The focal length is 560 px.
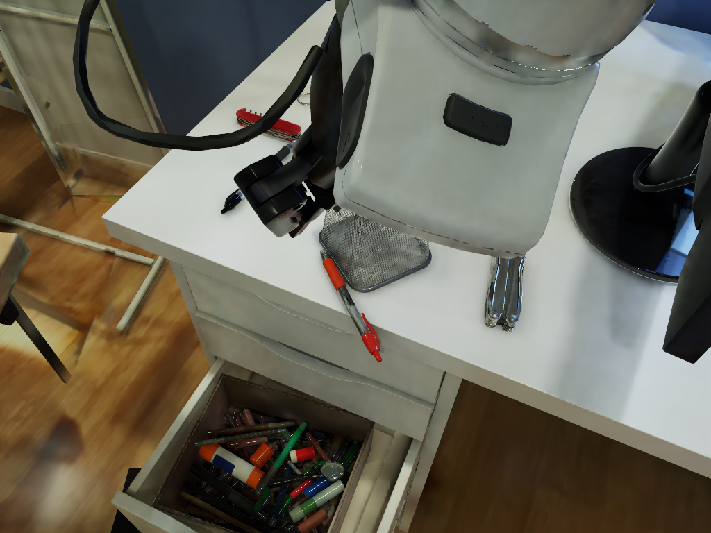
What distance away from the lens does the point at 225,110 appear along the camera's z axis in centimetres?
75.5

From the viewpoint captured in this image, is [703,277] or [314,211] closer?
[314,211]

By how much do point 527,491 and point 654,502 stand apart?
0.26 m

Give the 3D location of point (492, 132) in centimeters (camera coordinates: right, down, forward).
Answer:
(3.9, -3.8, 16.0)

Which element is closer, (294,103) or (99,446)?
(294,103)

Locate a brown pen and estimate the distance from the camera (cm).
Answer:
[281,425], 81.8 cm

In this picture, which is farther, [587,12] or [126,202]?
[126,202]

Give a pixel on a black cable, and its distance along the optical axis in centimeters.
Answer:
(688,179), 52.5 centimeters

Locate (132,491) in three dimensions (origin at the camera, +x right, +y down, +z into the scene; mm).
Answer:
(-280, 282, 708)

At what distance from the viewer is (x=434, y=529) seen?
3.671ft

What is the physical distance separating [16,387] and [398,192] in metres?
1.41

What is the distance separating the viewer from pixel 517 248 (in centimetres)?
17.0

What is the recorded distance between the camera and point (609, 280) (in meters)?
0.59

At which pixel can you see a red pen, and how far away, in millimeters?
(371, 343), 520 millimeters

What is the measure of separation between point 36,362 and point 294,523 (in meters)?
0.90

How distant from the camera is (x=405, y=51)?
155 mm

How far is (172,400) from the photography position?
1.28 metres

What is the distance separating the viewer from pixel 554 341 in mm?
540

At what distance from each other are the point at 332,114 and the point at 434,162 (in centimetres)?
8.2

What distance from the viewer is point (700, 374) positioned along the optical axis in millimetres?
522
